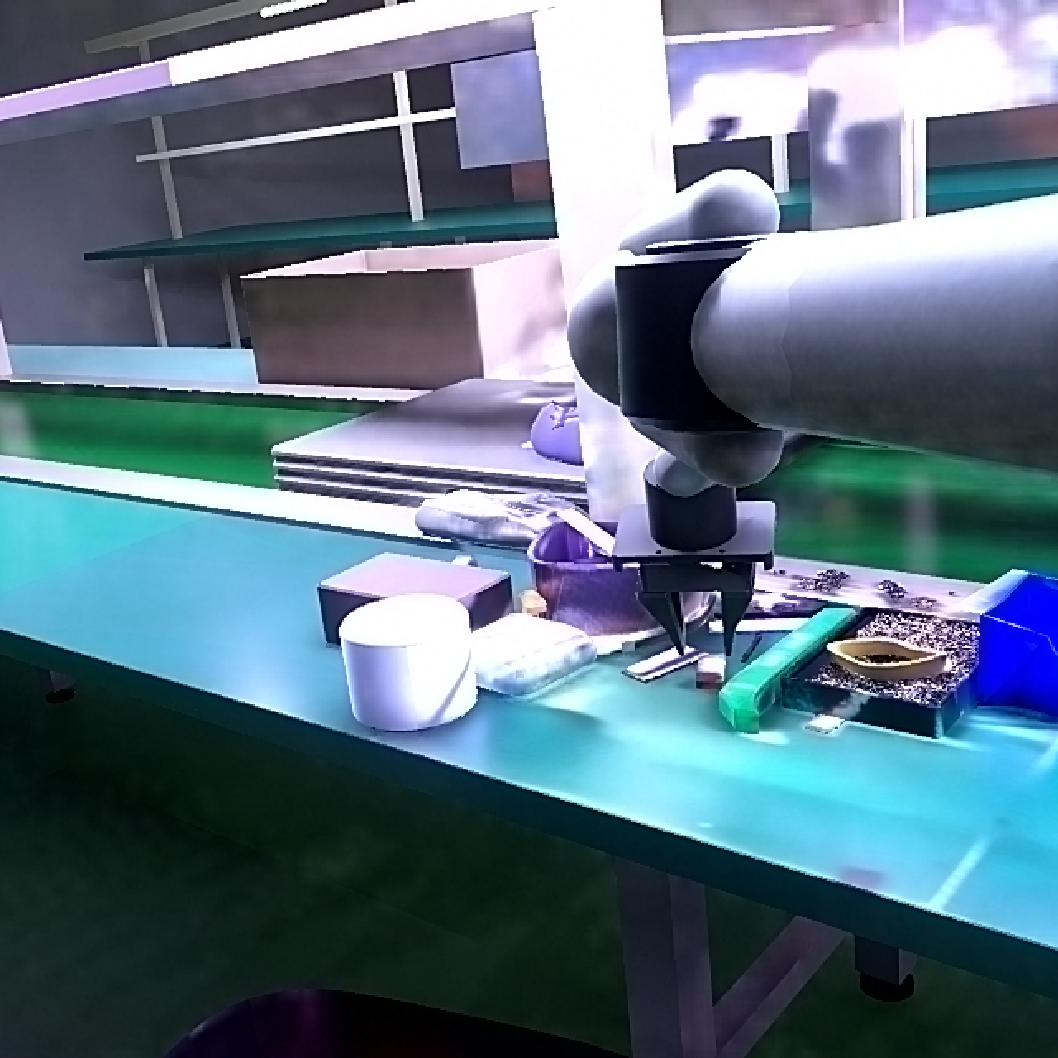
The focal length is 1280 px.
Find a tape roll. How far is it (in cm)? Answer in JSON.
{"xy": [936, 665], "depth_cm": 80.7}
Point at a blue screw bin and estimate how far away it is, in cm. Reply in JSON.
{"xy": [1055, 670], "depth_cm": 77.0}
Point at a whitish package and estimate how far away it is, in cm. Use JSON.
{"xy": [501, 652], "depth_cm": 92.0}
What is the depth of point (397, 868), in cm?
214.7
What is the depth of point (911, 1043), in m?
1.61
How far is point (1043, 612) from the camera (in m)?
0.86
